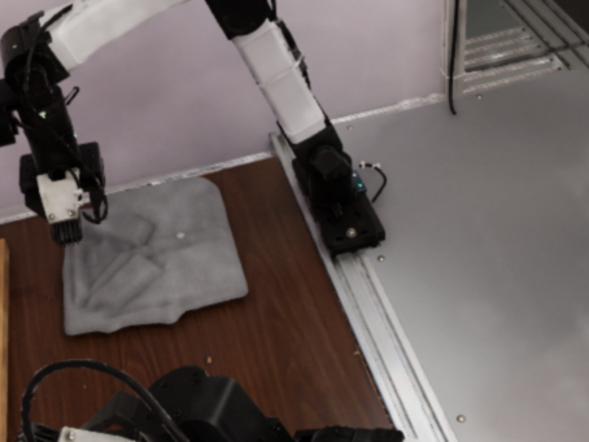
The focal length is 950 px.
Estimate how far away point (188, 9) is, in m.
1.38
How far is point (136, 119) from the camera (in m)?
1.48
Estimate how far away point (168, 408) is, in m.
0.60
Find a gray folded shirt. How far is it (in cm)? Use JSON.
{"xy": [143, 271], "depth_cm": 129.4}
